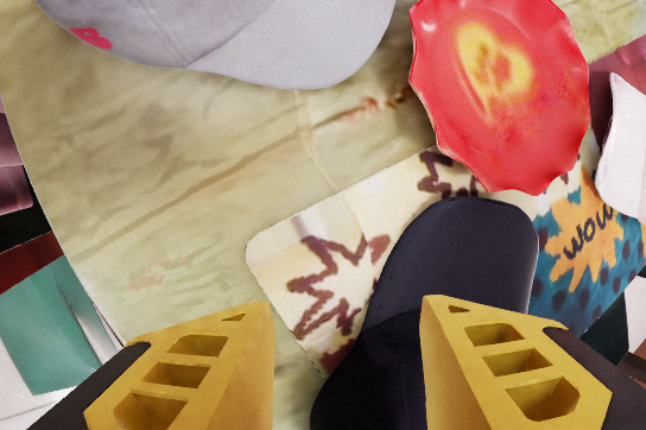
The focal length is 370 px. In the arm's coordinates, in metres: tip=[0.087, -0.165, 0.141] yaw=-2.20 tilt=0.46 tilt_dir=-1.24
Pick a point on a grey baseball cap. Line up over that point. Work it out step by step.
Grey baseball cap: pixel (259, 2)
Spot straight below the gripper: (278, 214)
Error right in the image ≈ -0.012 m
Error up in the image ≈ 0.134 m
Image right, in the arm's axes = (cos(yaw), sin(yaw)) = (cos(-2.20), sin(-2.20)) = (-0.589, -0.808)
Image up, in the arm's axes = (-sin(yaw), cos(yaw)) = (0.808, -0.589)
Move = error right · image right + error up · image up = -0.012 · (-0.589, -0.808) + 0.134 · (0.808, -0.589) = (0.115, -0.069) m
Target = tip + move = (0.087, -0.165) + (0.115, -0.069) = (0.202, -0.234) m
Distance to move = √(0.115² + (-0.069)²) = 0.134 m
Lined up before the move (within 0.02 m)? 0.134 ≥ 0.02, so no
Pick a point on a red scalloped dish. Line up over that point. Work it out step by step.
Red scalloped dish: pixel (493, 21)
Spot straight below the gripper: (278, 214)
Error right in the image ≈ 0.193 m
Error up in the image ≈ 0.156 m
Image right, in the arm's axes = (cos(yaw), sin(yaw)) = (cos(-2.20), sin(-2.20)) = (-0.589, -0.808)
Image up, in the arm's axes = (-sin(yaw), cos(yaw)) = (0.808, -0.589)
Move = error right · image right + error up · image up = 0.193 · (-0.589, -0.808) + 0.156 · (0.808, -0.589) = (0.012, -0.248) m
Target = tip + move = (0.087, -0.165) + (0.012, -0.248) = (0.099, -0.413) m
Distance to move = √(0.012² + (-0.248)²) = 0.248 m
Lined up before the move (within 0.02 m)? 0.248 ≥ 0.02, so no
